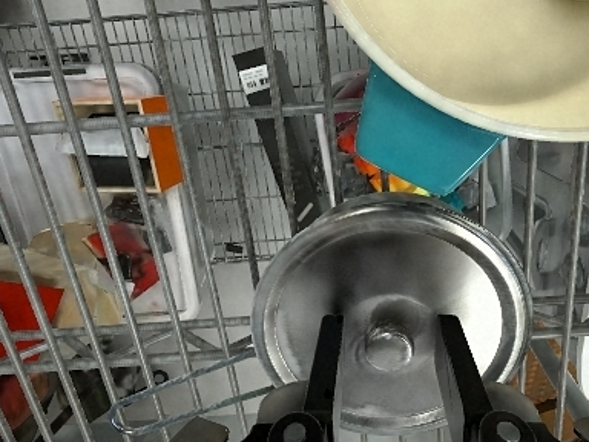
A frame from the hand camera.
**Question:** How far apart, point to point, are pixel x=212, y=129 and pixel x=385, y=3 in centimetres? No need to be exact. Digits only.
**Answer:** 84

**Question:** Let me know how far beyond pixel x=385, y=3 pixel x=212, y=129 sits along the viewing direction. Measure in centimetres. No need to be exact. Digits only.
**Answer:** 80

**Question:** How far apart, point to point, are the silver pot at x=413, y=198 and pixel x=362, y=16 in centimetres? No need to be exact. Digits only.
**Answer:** 7

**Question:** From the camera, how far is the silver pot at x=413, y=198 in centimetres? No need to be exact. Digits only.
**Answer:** 12

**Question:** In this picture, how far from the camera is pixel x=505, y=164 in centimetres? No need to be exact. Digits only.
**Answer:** 52

